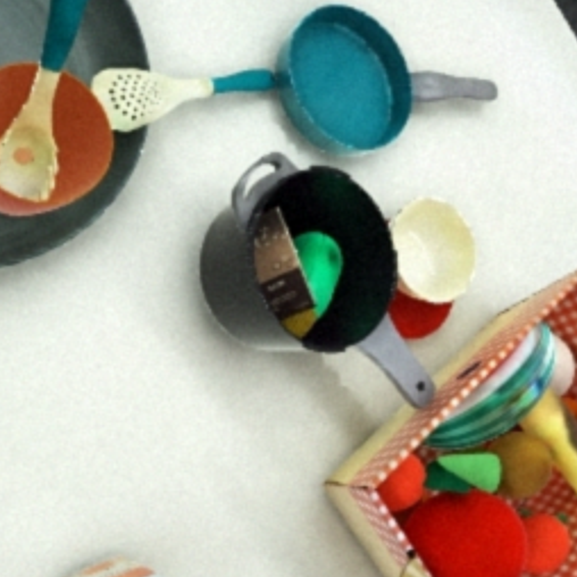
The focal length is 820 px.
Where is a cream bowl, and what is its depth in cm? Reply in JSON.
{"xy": [444, 273], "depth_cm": 64.5}
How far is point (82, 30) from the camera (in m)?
0.54
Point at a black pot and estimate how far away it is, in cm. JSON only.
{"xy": [246, 319], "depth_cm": 50.8}
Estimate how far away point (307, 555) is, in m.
0.57
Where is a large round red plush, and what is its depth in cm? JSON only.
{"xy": [455, 532], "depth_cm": 50.9}
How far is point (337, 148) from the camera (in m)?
0.61
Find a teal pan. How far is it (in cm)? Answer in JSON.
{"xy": [332, 82], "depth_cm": 63.6}
